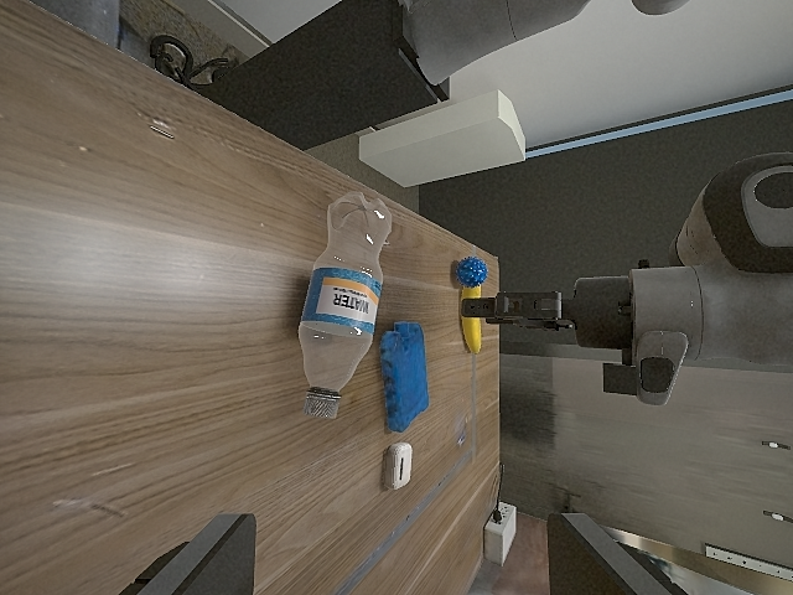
Wrist camera up/down from the gripper axis toward the point at (742, 169):
up
the blue ice pack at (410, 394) side relative to gripper (left/right):
right
Own-frame vertical end effector shift toward the water bottle at (354, 244):
up
finger alignment to the point at (77, 360) (inches; positive means right and down):
[-7.1, -1.3]
forward distance from the gripper tips along the tool axis to the water bottle at (354, 244) (inches):
9.0
the blue ice pack along-axis offset from the gripper tips (inches):
15.5
side offset from the gripper to the point at (103, 538) (inches; positive means right):
-6.8
depth at the point at (742, 169) (inches):
11.1
